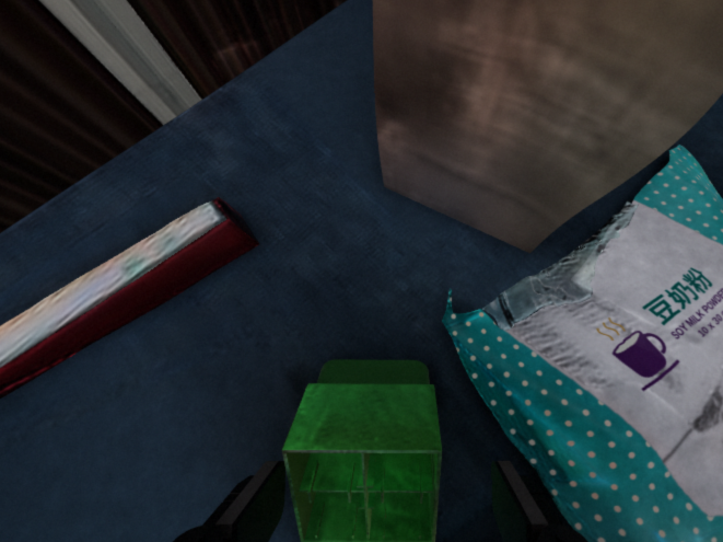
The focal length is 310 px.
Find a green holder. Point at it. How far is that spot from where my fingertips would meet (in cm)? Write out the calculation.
Where the fingertips would meet: pixel (389, 475), depth ≈ 13.4 cm
Green holder: pixel (337, 468), depth ≈ 14.6 cm
Ahead = object depth − fingertip depth = 14.6 − 13.4 = 1.2 cm
Right of the fingertips ≈ -2.5 cm
Down from the fingertips ≈ 0.4 cm
Distance = √(ahead² + right² + down²) = √(1.2² + (-2.5)² + 0.4²) = 2.8 cm
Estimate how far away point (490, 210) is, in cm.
19.2
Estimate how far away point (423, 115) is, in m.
0.145
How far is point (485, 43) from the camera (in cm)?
10.4
